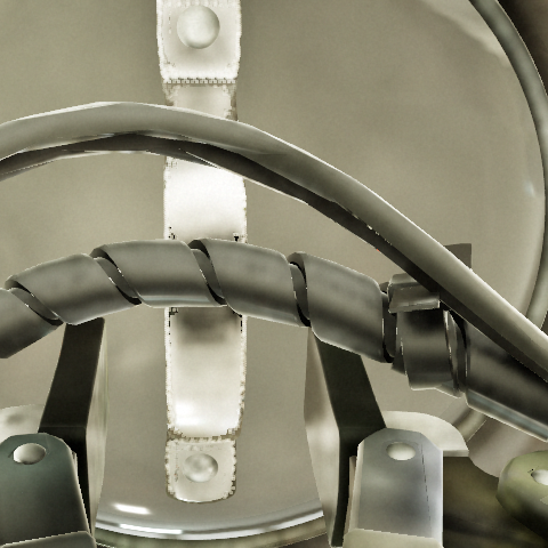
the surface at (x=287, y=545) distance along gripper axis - 47 millimetres
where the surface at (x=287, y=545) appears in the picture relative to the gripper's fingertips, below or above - below
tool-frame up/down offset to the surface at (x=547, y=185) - 11 millimetres up
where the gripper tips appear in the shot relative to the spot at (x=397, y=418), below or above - above
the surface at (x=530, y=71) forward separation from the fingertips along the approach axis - 56 millimetres
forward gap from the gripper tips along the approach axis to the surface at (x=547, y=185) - 56 millimetres
